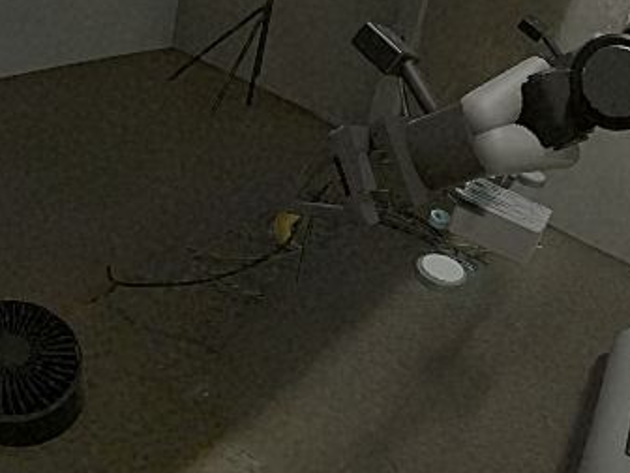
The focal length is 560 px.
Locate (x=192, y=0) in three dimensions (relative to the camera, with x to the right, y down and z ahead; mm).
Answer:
(-501, -902, 2017)

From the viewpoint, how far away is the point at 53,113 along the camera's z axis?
1476mm

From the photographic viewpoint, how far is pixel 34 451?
0.667m

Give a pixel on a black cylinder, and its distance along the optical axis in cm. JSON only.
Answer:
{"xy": [12, 346], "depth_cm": 69.7}

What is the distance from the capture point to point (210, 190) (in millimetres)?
1313

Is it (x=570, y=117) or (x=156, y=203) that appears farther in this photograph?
(x=156, y=203)

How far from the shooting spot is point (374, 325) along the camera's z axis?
1028 millimetres

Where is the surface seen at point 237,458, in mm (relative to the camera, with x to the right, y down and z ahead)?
(-114, 311, 739)

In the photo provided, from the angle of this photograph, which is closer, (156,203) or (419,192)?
(419,192)

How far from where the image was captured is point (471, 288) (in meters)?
1.179

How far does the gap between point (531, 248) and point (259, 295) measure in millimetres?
514

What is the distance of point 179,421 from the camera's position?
772 mm

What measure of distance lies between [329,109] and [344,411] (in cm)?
117.7

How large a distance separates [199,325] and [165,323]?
5.8 cm

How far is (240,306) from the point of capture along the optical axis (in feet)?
3.294

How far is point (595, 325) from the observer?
1.129 m

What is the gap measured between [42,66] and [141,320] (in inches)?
49.25
